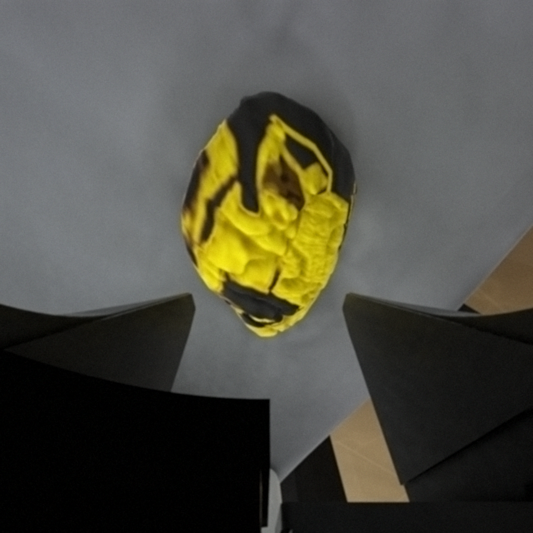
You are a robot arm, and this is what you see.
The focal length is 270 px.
The arm's lateral step to align the jaws with pixel (342, 349) is 8.8 centimeters right.
The lateral offset of pixel (233, 61) from the gripper fingertips is 2.9 centimeters left.
Counting only the direction the gripper points, pixel (342, 349) is ahead of the jaw tips by 8.4 centimeters.
The side-to-side move that centers the gripper on pixel (466, 5) is 16.1 centimeters right.
Ignoring sideways offset, pixel (466, 5) is ahead of the fingertips along the gripper's pointing direction by 21.6 centimeters.
To be level with pixel (233, 61), the gripper must still advance 19.8 centimeters.
